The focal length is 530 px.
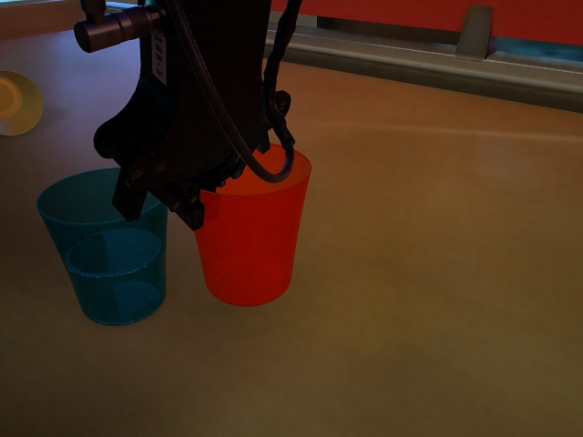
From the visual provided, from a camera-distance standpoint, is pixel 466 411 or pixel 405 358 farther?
pixel 405 358

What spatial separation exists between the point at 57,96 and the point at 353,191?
1.660ft

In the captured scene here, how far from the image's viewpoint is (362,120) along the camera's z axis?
26.60 inches

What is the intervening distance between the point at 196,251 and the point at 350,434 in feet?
0.64

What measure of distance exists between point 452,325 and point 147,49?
24.1cm

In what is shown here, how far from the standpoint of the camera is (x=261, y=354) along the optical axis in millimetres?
308

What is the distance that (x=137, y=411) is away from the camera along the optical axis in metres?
0.27

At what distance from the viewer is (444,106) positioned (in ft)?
2.40

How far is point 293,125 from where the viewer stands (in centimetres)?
66.0

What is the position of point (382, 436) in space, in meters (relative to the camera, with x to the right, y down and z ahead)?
(0.044, 0.107, 0.259)

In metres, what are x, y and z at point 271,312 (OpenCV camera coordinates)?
(-0.013, 0.061, 0.341)

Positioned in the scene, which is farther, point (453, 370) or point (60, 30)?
point (60, 30)

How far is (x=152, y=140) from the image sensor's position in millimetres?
211

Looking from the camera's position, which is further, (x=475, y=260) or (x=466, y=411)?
(x=475, y=260)

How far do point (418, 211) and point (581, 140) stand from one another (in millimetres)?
286

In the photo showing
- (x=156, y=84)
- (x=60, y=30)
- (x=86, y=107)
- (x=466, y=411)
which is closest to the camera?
(x=156, y=84)

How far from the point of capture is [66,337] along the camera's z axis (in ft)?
1.05

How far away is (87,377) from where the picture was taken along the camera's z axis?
29.2 cm

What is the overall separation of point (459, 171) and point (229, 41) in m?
0.39

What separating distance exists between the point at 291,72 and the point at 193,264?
583mm

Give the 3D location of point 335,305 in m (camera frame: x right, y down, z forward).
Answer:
(0.029, 0.057, 0.348)

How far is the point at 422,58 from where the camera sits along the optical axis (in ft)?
2.77

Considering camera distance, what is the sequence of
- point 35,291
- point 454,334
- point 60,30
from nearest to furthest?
point 454,334 < point 35,291 < point 60,30
